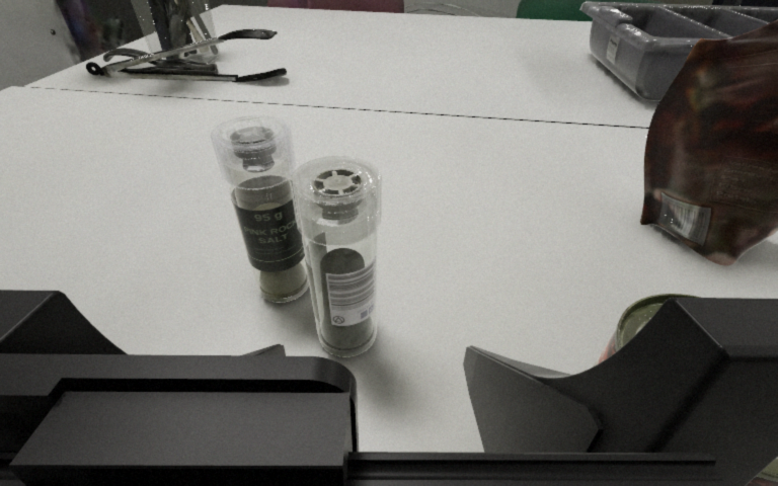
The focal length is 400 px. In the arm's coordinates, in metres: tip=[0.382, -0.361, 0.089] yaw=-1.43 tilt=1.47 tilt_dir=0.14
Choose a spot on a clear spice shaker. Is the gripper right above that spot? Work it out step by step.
Clear spice shaker: pixel (334, 275)
Spot straight below the gripper: (376, 454)
Error right in the picture ~ -0.024 m
Error up in the picture ~ 0.062 m
Picture right, in the arm's axes = (cos(yaw), sin(yaw)) = (cos(-1.43), sin(-1.43)) = (0.140, -0.990)
Picture up, in the arm's axes = (-sin(yaw), cos(yaw)) = (0.990, 0.140)
Move = error right * picture right + error up * picture up = -0.024 * (0.140, -0.990) + 0.062 * (0.990, 0.140) = (0.058, 0.032) m
New position = tip + move = (0.382, -0.361) + (0.058, 0.032) = (0.440, -0.329) m
Length of the move = sqrt(0.058**2 + 0.032**2) = 0.066 m
Lined up (within 0.02 m)? 0.066 >= 0.02, so no
